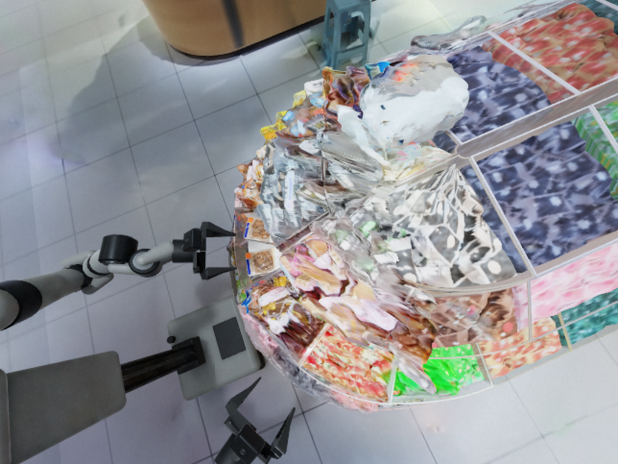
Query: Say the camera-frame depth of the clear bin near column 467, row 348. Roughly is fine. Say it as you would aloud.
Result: forty-three centimetres
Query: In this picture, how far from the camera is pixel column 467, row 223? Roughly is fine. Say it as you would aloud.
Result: forty-two centimetres
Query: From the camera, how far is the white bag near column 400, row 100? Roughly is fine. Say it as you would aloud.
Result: thirty-seven centimetres
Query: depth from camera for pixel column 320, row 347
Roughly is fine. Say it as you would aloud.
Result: sixty-one centimetres
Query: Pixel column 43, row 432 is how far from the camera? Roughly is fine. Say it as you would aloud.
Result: forty-three centimetres
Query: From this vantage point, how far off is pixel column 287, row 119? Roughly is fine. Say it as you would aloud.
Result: fifty-nine centimetres
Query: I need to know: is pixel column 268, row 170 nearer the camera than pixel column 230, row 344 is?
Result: yep
